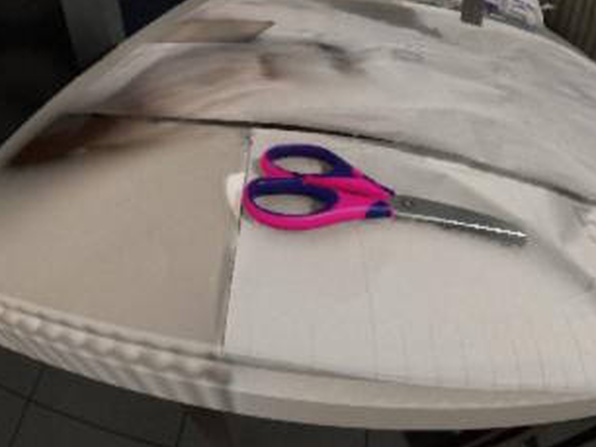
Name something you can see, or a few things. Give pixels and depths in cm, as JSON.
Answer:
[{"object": "pink handled scissors", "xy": [362, 190], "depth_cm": 15.7}, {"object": "long white paper sheet", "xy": [544, 121], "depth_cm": 23.0}]

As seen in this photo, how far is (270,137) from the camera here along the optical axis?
0.651ft

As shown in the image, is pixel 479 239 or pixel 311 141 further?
pixel 311 141

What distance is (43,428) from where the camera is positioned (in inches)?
27.75

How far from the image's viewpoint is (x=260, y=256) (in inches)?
5.47

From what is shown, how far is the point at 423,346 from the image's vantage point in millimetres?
111

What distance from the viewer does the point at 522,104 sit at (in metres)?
0.251

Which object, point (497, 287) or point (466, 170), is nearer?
point (497, 287)

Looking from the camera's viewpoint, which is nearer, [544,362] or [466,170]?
[544,362]

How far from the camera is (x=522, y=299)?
0.405 ft

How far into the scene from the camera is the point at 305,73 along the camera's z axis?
0.263 meters

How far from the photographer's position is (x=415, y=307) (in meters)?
0.123

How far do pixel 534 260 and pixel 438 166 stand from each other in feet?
0.232

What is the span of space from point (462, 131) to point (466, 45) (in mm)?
246

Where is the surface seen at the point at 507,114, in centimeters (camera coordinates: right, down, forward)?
(15.5, -7.9, 23.0)

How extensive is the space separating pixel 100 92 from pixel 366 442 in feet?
3.020

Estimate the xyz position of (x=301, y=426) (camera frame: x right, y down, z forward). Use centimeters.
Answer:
(2.5, 50.8, 82.0)

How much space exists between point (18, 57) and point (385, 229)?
1.964 metres
